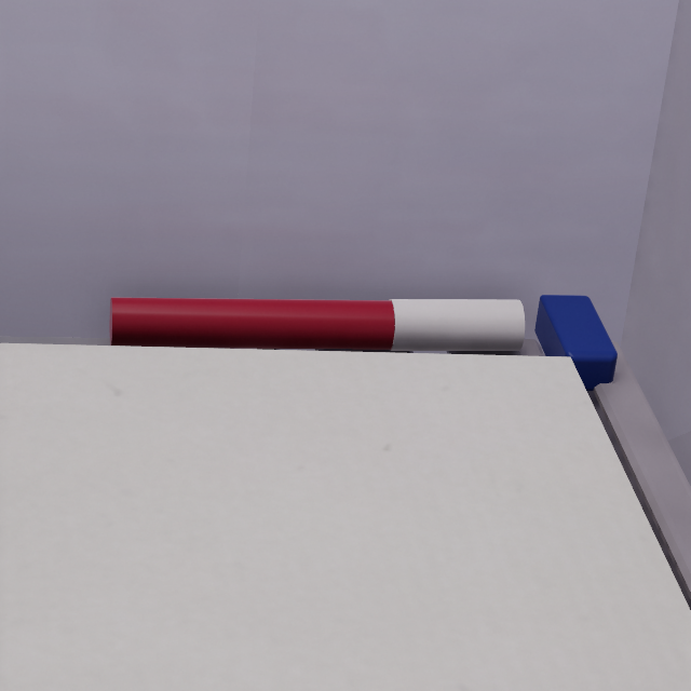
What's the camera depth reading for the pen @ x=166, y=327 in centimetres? 46.2 cm
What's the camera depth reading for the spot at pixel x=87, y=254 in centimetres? 50.2 cm
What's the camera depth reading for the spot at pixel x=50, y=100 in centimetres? 48.3 cm
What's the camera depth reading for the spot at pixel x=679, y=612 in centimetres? 38.0 cm
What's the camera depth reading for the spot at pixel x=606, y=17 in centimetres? 48.9 cm
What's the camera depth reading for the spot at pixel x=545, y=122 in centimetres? 50.0 cm
